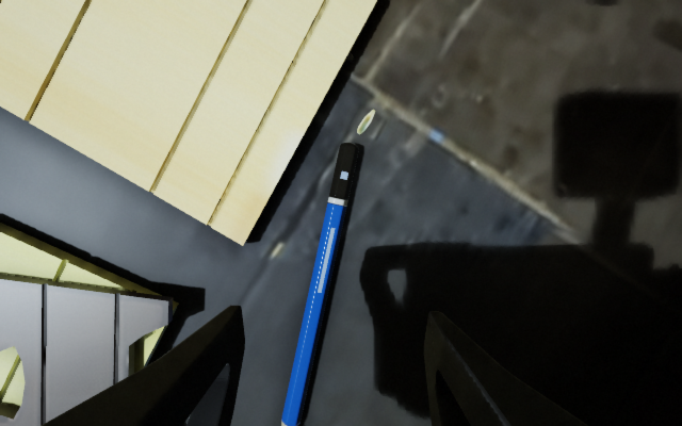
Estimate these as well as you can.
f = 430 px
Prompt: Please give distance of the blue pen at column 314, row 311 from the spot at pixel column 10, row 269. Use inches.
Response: It's about 4.6 in.

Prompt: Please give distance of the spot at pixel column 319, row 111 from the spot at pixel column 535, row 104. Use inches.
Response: It's about 3.7 in.

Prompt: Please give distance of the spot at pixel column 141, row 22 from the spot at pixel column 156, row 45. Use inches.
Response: It's about 0.4 in.

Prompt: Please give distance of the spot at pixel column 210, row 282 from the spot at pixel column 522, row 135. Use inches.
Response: It's about 5.8 in.

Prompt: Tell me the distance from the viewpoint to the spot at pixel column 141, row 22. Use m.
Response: 0.161 m.

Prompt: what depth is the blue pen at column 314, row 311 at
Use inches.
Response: Approximately 6.9 in.

